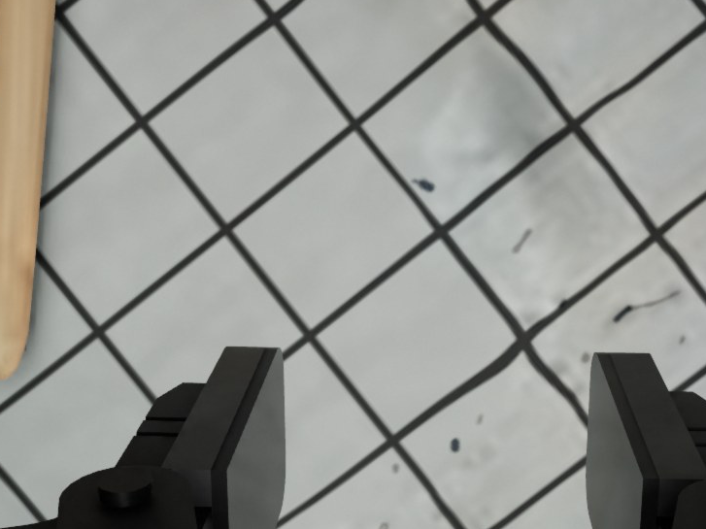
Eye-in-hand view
Question: Depth of the surface at [62, 94] from the viewer? Use cm. Leave out the unit.
Answer: 34.1

Question: Depth of the surface at [700, 67] from the viewer? Use cm. Leave out the unit.
Answer: 33.0

Question: Depth of the surface at [376, 352] from the viewer? Use cm. Leave out the unit.
Answer: 34.4

Question: Depth of the surface at [579, 168] from the viewer? Use cm. Leave out the unit.
Answer: 33.5

Question: Depth of the surface at [590, 54] from the viewer? Use cm. Leave out the unit.
Answer: 33.1

Question: Depth of the surface at [600, 74] from the viewer? Use cm. Leave out the unit.
Answer: 33.1

Question: Checking: how far is the surface at [225, 209] from my camera right now? Use cm. Leave out the unit.
Answer: 34.2

Question: how far is it the surface at [579, 168] to the surface at [225, 209]
Use cm. Leave out the unit.
Answer: 10.0

